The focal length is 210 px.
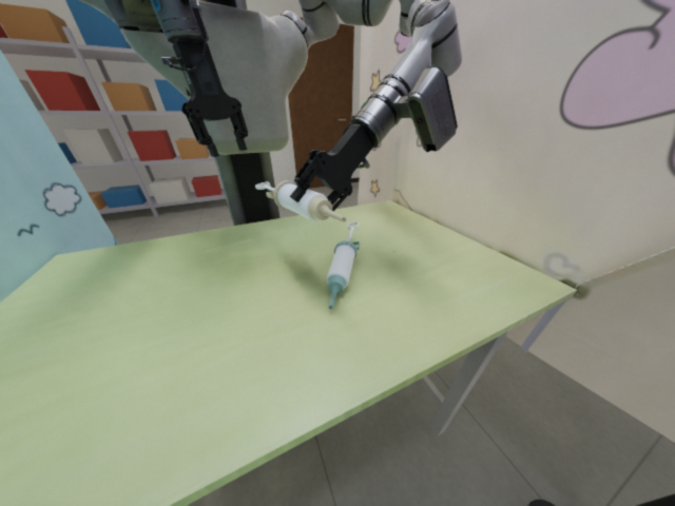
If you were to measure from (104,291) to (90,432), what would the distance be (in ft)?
0.960

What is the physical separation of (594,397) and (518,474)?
545 millimetres

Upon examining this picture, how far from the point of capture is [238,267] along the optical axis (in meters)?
0.483

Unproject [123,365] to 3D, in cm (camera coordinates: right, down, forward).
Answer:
(-29.1, 15.3, 29.1)

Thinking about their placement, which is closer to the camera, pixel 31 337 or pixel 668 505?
pixel 31 337

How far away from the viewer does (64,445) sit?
21.9 cm

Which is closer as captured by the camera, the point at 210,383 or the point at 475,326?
the point at 210,383

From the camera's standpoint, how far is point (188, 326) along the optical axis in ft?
1.133

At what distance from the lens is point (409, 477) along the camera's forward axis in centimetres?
71.9

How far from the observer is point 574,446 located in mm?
783

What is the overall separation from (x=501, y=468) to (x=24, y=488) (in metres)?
1.136

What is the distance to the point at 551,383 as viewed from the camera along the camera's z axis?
38.18 inches

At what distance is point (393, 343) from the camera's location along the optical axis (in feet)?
1.039

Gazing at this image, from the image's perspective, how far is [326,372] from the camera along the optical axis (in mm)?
280

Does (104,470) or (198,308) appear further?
(198,308)

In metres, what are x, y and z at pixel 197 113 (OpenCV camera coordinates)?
(-0.220, -0.220, 0.337)

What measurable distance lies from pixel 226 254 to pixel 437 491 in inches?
38.81
